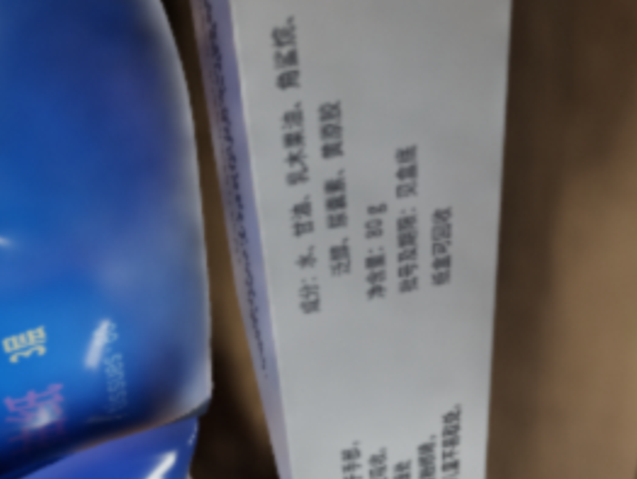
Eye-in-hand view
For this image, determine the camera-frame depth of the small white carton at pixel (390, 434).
5.9 inches
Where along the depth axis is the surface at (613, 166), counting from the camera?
4.4 inches
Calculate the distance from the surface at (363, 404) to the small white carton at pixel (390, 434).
0.3 inches
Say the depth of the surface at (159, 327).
6.8 inches
